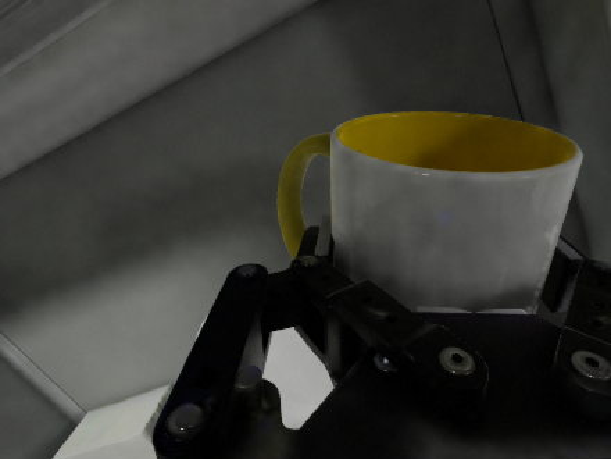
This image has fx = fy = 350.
Check whether point column 125, row 301 lies at a greater depth than point column 570, row 73.
A: Yes
B: No
A: Yes
Compared with point column 0, row 7, is point column 500, row 109 farther from the camera?
A: No
B: Yes
B: Yes
Guess how far point column 236, row 430 is from the lens.
A: 7.5 centimeters
B: 4.9 centimeters
A: 7.5 centimeters
Point column 97, row 182 or point column 561, row 189, which one's closer?
A: point column 97, row 182
B: point column 561, row 189
B: point column 561, row 189
How much distance lies between point column 0, row 7 and point column 97, row 182, point to point?
A: 19.7 centimeters
B: 35.0 centimeters
C: 11.1 centimeters
A: 19.7 centimeters
What's the 3D distance point column 561, row 189 to point column 570, row 73?
A: 8.2 centimeters
B: 12.2 centimeters
C: 5.5 centimeters
D: 3.7 centimeters
B: 12.2 centimeters
